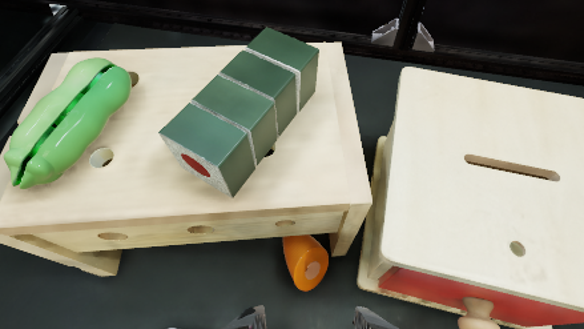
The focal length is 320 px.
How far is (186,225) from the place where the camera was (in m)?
0.203

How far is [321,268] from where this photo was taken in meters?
0.270

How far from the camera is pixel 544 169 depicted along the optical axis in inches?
7.76

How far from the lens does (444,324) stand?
0.257 meters

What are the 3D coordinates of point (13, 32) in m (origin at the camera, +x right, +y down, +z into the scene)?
(-0.365, -0.176, 0.435)

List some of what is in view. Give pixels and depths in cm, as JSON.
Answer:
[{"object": "bright green oblong toy", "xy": [57, 159], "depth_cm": 17.0}, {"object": "wooden box", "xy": [547, 249], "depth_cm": 17.4}, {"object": "green sushi slice", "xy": [248, 67], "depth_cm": 17.1}]

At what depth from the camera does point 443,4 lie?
0.339 meters

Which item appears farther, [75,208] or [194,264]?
[194,264]

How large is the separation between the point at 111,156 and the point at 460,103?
0.774ft

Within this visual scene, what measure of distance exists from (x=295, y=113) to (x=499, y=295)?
16.2cm

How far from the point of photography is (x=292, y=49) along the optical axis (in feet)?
0.575

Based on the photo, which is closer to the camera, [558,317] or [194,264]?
[558,317]

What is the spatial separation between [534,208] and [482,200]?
30mm

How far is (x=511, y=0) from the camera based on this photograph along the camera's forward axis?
0.319 meters

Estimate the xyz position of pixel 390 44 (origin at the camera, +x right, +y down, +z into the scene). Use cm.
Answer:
(12.2, -14.8, 37.6)

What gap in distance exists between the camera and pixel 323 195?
0.175 meters

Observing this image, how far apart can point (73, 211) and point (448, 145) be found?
0.221 m

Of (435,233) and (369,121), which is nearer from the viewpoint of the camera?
(435,233)
